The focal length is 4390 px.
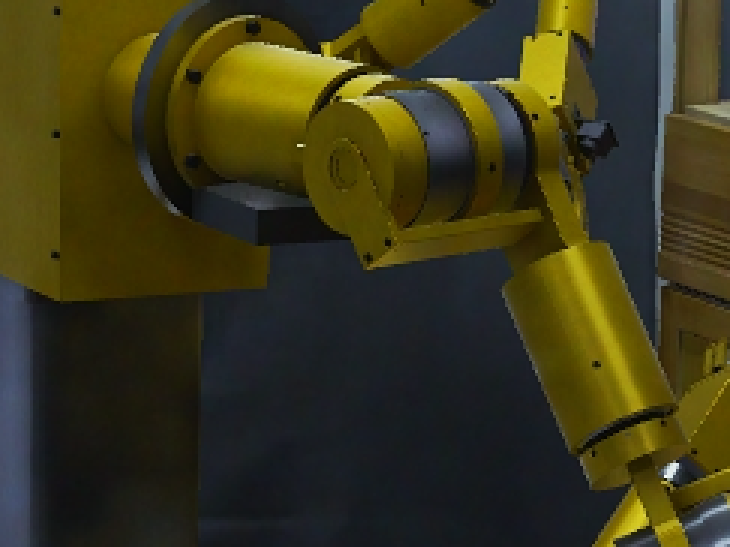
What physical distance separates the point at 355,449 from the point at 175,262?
1.053 metres

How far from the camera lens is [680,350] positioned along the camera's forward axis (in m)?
3.687

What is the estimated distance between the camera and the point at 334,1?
422.4 cm

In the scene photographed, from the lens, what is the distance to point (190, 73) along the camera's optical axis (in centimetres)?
314.3

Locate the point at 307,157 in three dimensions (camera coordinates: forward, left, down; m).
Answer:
(3.016, 0.039, -0.079)

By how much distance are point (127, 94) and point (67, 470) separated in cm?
32.5

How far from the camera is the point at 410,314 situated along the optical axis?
4306 millimetres

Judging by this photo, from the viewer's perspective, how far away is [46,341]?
10.988 feet

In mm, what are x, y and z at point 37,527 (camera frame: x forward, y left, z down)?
(3378, 251, 195)

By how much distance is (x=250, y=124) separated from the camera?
10.204 feet

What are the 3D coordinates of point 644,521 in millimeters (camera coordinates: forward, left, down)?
(3283, -209, 186)

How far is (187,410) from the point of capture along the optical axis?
134.24 inches

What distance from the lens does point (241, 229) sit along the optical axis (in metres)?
3.110

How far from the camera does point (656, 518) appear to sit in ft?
9.774

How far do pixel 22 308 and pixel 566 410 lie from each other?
54.2 centimetres

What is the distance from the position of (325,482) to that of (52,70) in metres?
1.154
